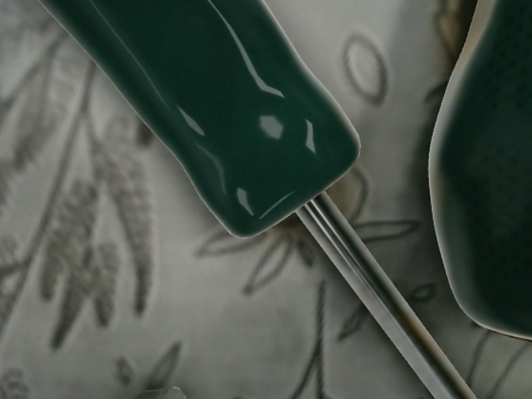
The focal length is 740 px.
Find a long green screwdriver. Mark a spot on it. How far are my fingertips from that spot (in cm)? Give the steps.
Where the fingertips would meet: pixel (397, 383), depth: about 10.1 cm
Long green screwdriver: pixel (180, 32), depth: about 8.3 cm
Ahead = object depth - fingertip depth = 8.3 - 10.1 = -1.8 cm
Right of the fingertips: about -2.7 cm
Down from the fingertips: about -4.4 cm
Total distance = sqrt(ahead^2 + right^2 + down^2) = sqrt((-1.8)^2 + (-2.7)^2 + (-4.4)^2) = 5.5 cm
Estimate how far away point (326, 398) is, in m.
0.11
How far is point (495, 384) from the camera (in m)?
0.11
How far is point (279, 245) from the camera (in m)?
0.11
